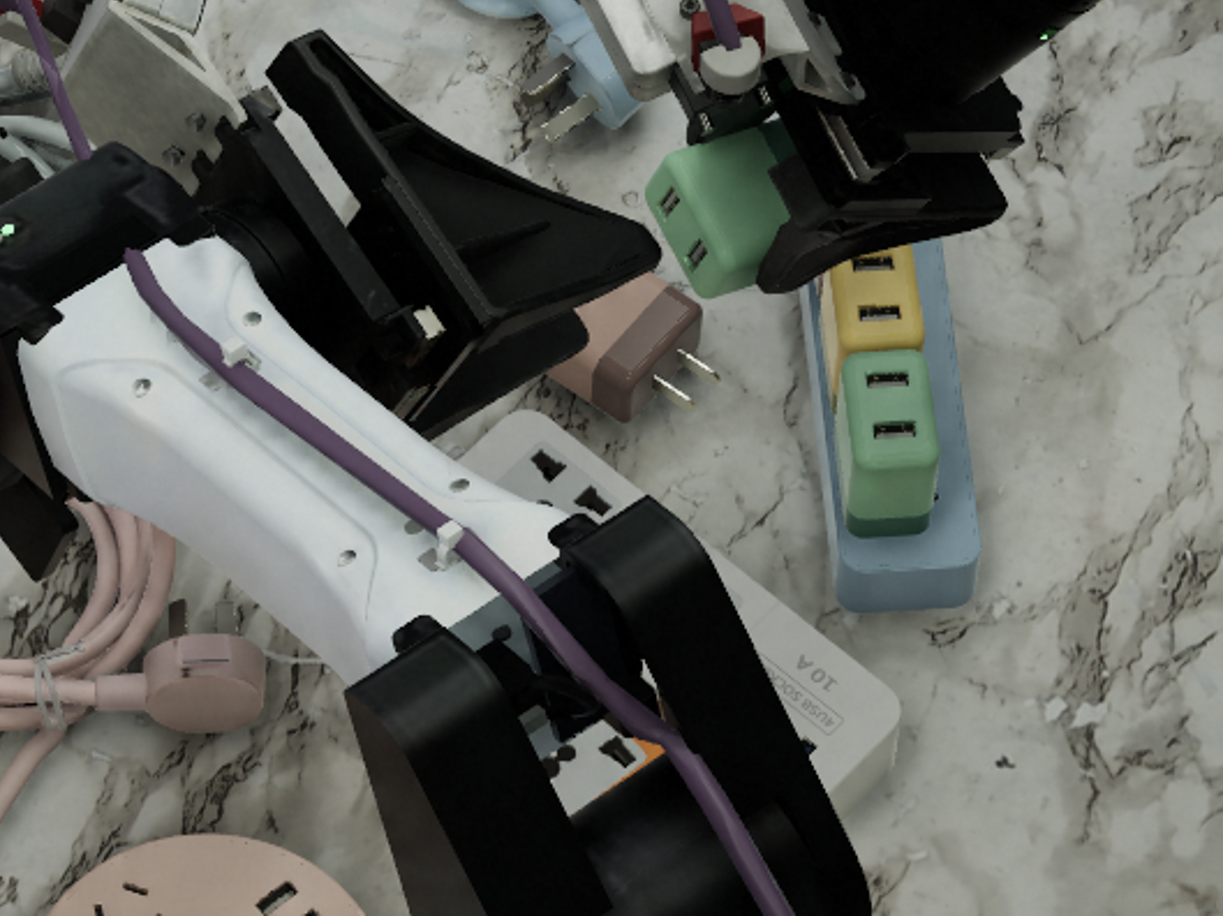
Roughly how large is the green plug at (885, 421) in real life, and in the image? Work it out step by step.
True span ≈ 5.8 cm
Opposite edges: (881, 351), (893, 536)
Apparent span = √((893 − 881)² + (536 − 351)²) = 185 px
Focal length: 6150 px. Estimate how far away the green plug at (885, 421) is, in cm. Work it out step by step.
Distance from the camera = focal length × true span ÷ apparent span = 6150 × 5.8 ÷ 185 = 192.8 cm
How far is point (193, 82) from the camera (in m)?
1.726
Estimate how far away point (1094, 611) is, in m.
1.904
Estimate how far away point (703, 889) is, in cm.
145.7
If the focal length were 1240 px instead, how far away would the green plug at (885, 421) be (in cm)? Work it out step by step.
Distance from the camera = focal length × true span ÷ apparent span = 1240 × 5.8 ÷ 185 = 38.9 cm
